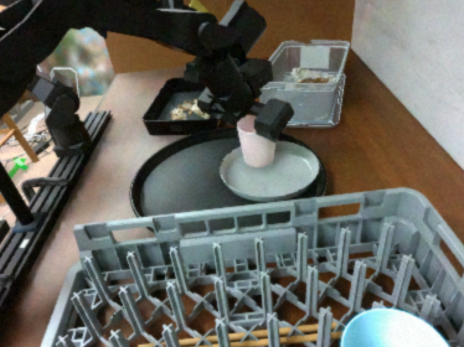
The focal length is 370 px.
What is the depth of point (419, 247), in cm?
49.8
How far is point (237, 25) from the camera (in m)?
0.553
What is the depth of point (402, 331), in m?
0.300
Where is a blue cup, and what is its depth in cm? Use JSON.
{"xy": [386, 342], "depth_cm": 31.4}
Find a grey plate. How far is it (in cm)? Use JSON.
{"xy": [299, 170], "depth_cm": 70.7}
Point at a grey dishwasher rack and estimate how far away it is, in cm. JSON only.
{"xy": [330, 238], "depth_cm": 53.9}
